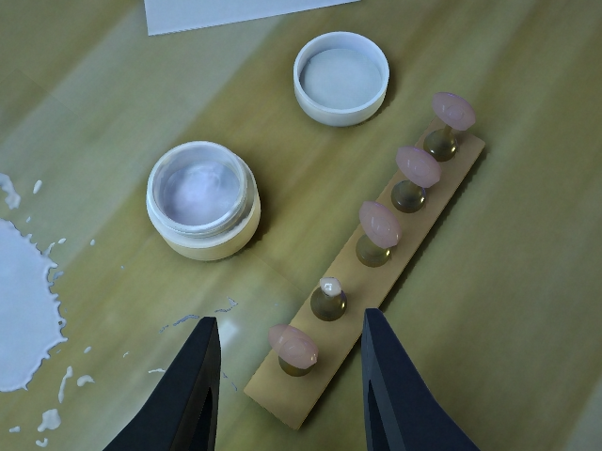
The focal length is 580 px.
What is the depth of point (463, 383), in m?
0.178
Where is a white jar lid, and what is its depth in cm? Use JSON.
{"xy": [337, 92], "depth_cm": 20.8}
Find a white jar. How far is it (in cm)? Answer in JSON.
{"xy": [207, 190], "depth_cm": 18.7}
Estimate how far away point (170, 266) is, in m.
0.192
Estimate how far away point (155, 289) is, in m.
0.189
